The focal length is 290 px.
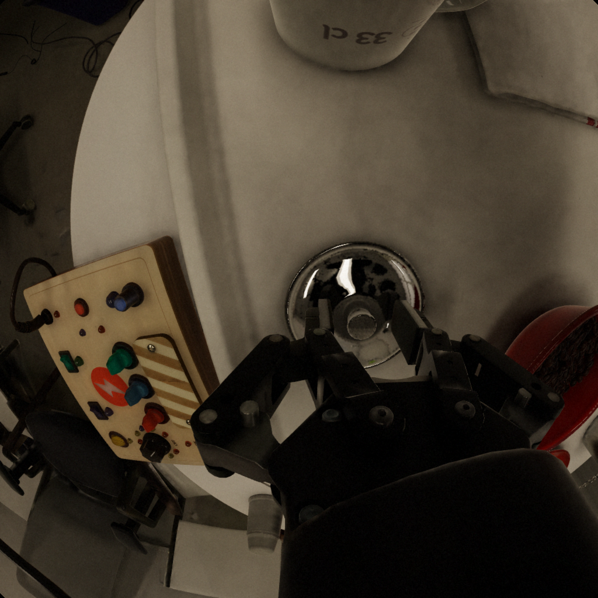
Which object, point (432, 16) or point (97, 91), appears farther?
point (97, 91)

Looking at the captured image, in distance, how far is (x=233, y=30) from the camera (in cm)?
11.6

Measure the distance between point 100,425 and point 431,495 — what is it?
0.291 m

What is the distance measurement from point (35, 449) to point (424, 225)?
1475 mm

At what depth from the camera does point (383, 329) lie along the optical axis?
0.576 ft

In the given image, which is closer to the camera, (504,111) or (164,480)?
(504,111)

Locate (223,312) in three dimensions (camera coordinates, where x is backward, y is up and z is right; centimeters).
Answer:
(-16.6, -0.8, -4.4)

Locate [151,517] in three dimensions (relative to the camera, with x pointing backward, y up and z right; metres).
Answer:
(-0.722, -0.774, -0.522)

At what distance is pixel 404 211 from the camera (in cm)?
15.9

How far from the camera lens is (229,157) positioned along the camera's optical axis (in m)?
0.150

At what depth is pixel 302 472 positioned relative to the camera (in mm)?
63

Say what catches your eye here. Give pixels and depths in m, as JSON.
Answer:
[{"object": "desk chair", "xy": [4, 200], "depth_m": 0.724}, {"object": "grey container", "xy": [261, 543], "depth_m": 0.227}, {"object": "red bowl", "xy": [529, 347], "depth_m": 0.154}]

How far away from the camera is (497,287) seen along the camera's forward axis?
0.175 metres

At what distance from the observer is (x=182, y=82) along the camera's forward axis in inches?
4.46

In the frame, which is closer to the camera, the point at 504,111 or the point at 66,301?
the point at 504,111

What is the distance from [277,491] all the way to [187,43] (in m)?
0.210

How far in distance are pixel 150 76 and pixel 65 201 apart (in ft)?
3.715

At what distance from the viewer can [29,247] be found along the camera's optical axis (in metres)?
0.921
